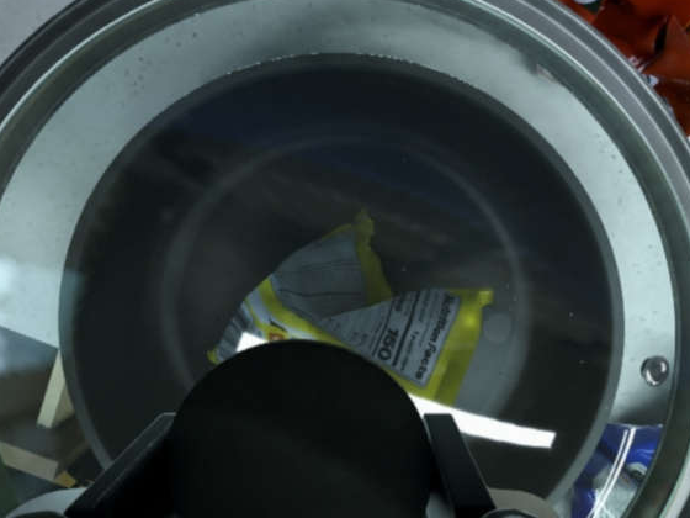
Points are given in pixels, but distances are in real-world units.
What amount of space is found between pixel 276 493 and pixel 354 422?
0.02 metres

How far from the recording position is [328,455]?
0.286 feet

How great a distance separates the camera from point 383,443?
8.7cm

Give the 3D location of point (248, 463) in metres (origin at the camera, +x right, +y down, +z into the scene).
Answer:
(-0.020, 0.043, 0.088)

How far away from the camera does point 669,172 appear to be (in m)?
0.13

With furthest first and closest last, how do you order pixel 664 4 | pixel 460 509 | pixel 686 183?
pixel 664 4 > pixel 686 183 > pixel 460 509

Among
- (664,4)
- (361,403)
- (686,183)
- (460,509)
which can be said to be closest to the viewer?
(460,509)

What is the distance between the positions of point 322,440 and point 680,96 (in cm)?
22.3

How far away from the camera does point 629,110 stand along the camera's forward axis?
0.13 meters

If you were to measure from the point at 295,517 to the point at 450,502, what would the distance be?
37mm

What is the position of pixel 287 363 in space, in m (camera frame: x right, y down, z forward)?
(-0.012, 0.022, 0.087)

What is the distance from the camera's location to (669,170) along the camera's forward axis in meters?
0.13

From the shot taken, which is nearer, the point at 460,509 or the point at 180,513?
the point at 460,509

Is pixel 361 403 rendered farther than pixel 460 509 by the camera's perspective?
Yes

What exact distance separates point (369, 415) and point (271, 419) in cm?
2.0

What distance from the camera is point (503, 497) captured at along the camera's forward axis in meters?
0.07

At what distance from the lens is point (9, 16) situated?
253mm

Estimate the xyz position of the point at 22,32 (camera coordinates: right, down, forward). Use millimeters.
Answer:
(-185, -129, 253)

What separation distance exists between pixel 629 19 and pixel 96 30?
0.23 m

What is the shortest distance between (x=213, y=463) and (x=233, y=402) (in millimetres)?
14

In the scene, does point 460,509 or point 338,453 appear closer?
point 460,509

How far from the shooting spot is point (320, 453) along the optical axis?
0.286 feet

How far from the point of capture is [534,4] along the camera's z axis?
5.00 inches
